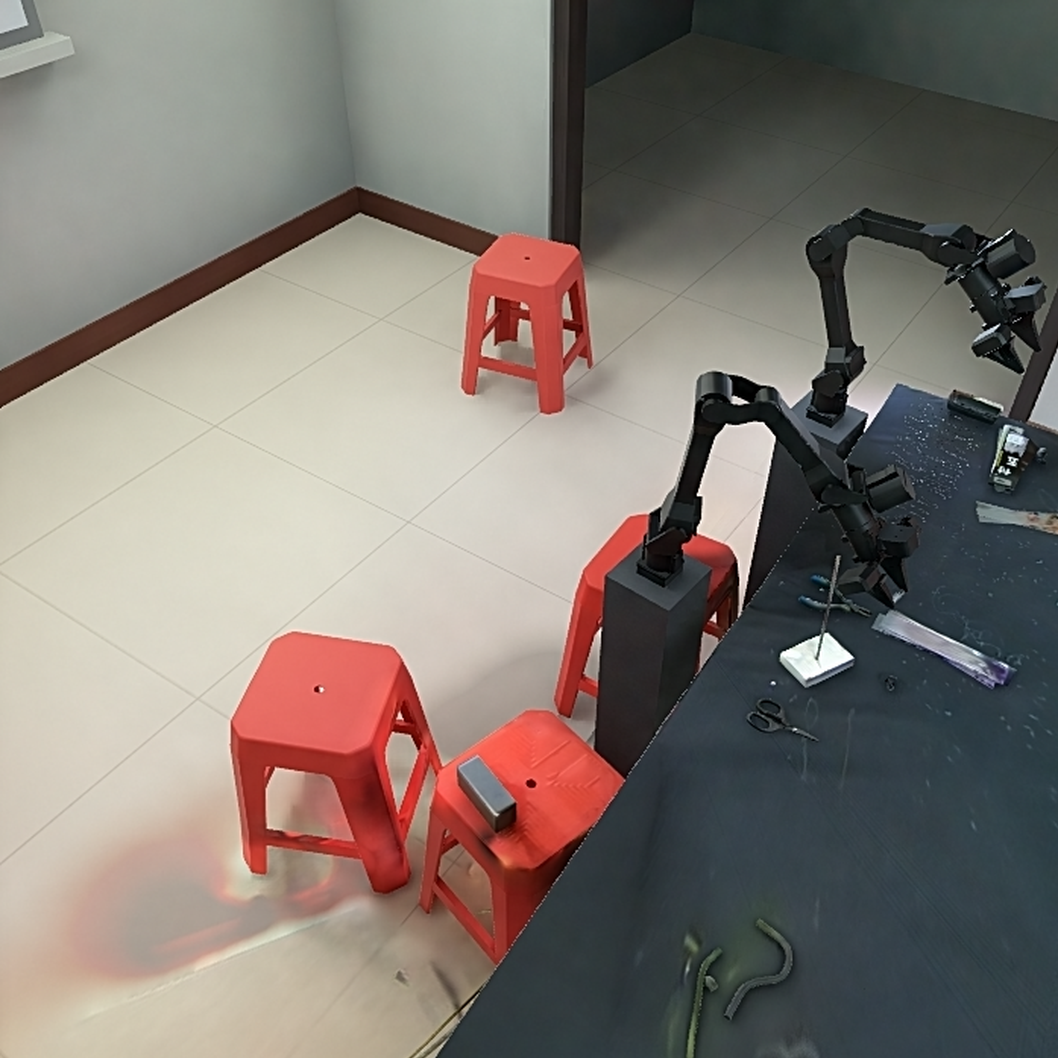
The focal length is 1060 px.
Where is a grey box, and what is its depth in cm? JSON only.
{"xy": [480, 784], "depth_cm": 186.5}
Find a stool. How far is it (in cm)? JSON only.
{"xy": [299, 726], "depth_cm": 201.1}
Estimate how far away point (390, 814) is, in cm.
212.2
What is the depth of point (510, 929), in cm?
192.0
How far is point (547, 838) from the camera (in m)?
1.86
